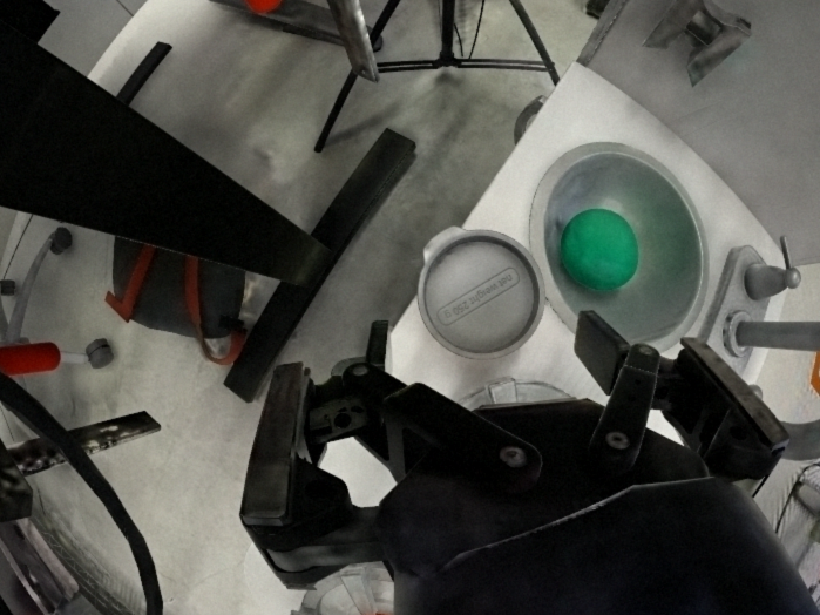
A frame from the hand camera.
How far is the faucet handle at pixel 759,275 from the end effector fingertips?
25.0 cm from the fingertips.
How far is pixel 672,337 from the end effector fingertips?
17.7 cm from the fingertips.
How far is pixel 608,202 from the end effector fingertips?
20.8 cm from the fingertips.
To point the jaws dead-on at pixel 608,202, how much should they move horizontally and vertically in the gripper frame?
The sideways and vertical offset from the gripper's axis to pixel 608,202 is 14.2 cm to the right and 5.1 cm up.
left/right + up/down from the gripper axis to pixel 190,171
Shift 19.7 cm to the left and 7.6 cm up.
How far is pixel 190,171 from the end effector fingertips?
23.4 cm from the fingertips.
